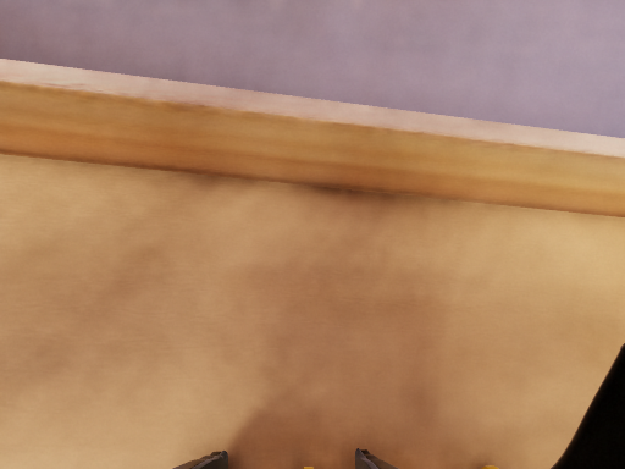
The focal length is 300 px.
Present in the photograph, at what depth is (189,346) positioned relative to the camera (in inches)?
5.14

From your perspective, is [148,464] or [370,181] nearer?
[148,464]

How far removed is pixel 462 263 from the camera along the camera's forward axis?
167 millimetres

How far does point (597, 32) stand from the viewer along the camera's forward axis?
6.59 inches

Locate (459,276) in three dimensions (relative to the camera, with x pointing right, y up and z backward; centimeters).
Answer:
(8.0, -2.3, -16.3)

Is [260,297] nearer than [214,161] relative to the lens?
Yes

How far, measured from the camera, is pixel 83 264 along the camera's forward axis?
0.142 m

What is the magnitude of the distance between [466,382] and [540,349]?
1.77 inches

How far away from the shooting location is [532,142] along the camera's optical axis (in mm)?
149

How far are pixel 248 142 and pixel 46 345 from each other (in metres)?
0.123

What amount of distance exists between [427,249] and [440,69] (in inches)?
4.38

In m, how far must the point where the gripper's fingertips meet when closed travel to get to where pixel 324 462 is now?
0.023

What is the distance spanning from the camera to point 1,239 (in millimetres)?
143

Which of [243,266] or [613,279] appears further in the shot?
[613,279]

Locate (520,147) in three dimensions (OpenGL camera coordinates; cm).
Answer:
(10.3, 4.3, -14.9)

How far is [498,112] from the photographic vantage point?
0.212 meters

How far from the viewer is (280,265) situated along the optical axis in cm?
15.4

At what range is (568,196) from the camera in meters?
0.181

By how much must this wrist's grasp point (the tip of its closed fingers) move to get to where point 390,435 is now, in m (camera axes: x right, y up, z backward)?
(0.039, -0.010, -0.020)

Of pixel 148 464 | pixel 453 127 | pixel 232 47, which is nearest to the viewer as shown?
pixel 148 464

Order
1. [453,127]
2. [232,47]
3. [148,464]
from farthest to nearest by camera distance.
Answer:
[232,47]
[453,127]
[148,464]

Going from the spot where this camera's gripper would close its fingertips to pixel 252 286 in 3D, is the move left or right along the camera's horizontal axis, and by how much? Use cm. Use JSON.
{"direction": "left", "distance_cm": 2.2}

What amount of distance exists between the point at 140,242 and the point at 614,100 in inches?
12.26

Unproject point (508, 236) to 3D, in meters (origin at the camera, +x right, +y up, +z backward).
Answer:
(0.118, -0.001, -0.180)

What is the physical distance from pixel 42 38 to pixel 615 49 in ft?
1.065

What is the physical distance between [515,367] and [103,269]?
201 mm
